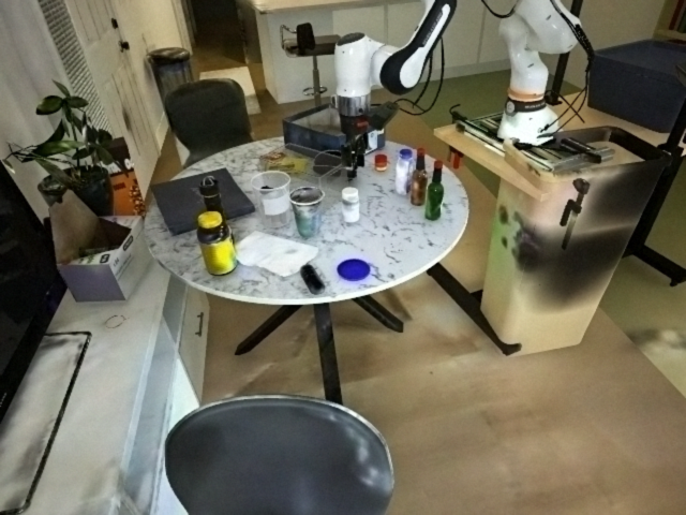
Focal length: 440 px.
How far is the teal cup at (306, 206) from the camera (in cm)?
126.0
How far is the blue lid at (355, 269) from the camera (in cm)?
115.2
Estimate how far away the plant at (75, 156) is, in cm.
135.0
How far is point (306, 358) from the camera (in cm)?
184.8
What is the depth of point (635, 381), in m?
1.699
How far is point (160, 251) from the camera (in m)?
1.245
